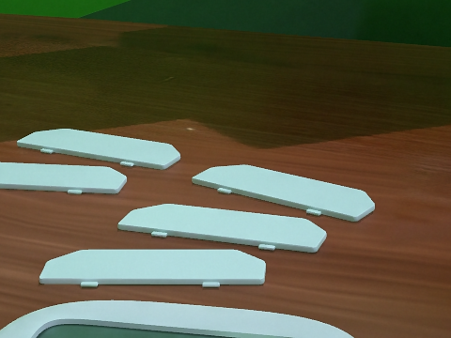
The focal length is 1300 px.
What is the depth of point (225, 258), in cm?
30.3
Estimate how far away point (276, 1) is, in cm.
84.5
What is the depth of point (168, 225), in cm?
32.3
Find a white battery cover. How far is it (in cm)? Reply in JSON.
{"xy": [101, 263], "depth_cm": 30.4}
